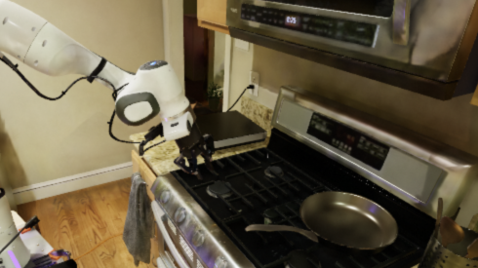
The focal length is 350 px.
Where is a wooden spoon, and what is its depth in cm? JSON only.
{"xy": [456, 236], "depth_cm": 73.4}
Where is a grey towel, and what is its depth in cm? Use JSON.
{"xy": [141, 220], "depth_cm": 160.3}
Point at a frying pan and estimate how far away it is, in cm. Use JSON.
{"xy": [336, 210], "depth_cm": 112.2}
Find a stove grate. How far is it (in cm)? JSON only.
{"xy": [390, 260], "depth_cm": 93.5}
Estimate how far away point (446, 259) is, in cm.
76.5
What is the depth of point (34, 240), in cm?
119.3
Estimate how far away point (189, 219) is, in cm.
111.1
